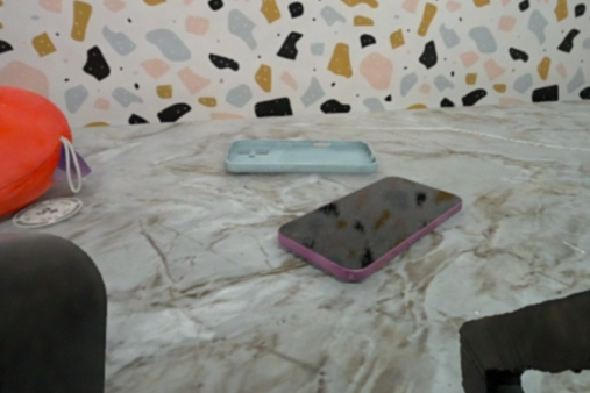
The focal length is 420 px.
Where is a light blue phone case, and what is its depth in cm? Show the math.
Position in the image: (354, 157)
Opposite edges: (224, 156), (375, 156)
Apparent size = 375 - 224 = 151 px
Physical size ≈ 15.7 cm
Depth = focal length · physical size / apparent size = 420 · 15.7 / 151 = 43.7 cm
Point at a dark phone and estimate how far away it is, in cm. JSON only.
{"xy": [386, 223], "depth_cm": 29.0}
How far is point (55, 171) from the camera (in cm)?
32.3
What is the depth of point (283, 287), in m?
0.24
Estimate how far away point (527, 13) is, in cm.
69.8
